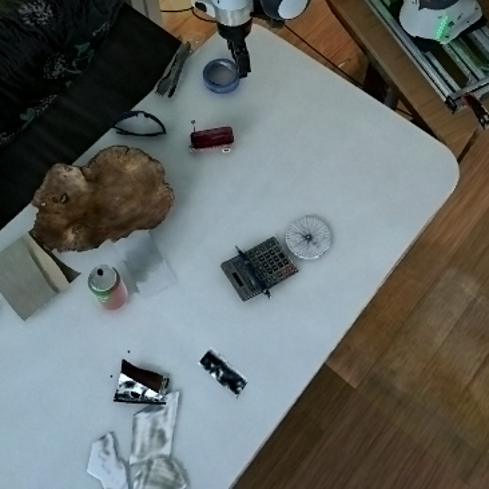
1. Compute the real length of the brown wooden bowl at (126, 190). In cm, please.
close to 29 centimeters
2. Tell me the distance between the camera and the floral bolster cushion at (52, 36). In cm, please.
203 centimeters from the camera.
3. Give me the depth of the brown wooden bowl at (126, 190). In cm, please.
The depth is 169 centimeters.
